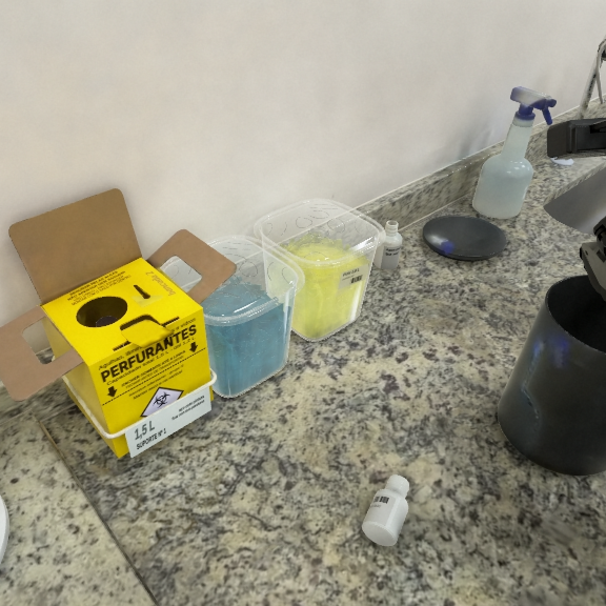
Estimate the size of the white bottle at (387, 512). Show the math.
Physical span ≈ 4.8 cm
Edge pixels: (375, 542), (396, 492)
Span in the image = √((396 − 375)² + (542 − 492)²) = 54 px
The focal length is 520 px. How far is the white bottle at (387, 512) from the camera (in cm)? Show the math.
Depth = focal length × physical span ÷ span in the image = 520 × 4.8 ÷ 54 = 46.2 cm
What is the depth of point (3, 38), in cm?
40.6
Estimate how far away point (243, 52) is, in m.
0.55
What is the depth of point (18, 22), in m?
0.41
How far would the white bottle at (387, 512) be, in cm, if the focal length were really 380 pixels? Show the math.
Depth = focal length × physical span ÷ span in the image = 380 × 4.8 ÷ 54 = 33.8 cm
